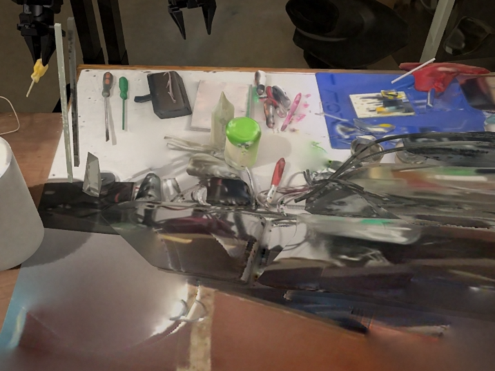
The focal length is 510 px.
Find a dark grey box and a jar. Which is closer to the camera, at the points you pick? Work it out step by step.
Dark grey box: at (160, 101), depth ≈ 129.2 cm
Jar: at (243, 144), depth ≈ 110.7 cm
Comparison: 110.7 < 129.2
Closer to the camera: jar
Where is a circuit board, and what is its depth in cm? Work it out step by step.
Location: (399, 105)
Opposite edges: (353, 105), (409, 101)
Span in the image = √((409 − 353)² + (105 − 101)²) = 56 px
Physical span ≈ 15.3 cm
Distance = focal length × physical span ÷ span in the image = 510 × 15.3 ÷ 56 = 139.3 cm
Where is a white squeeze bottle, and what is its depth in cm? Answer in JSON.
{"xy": [217, 122], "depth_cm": 115.2}
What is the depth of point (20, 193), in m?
0.913
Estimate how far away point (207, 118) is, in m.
1.271
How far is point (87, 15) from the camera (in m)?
1.755
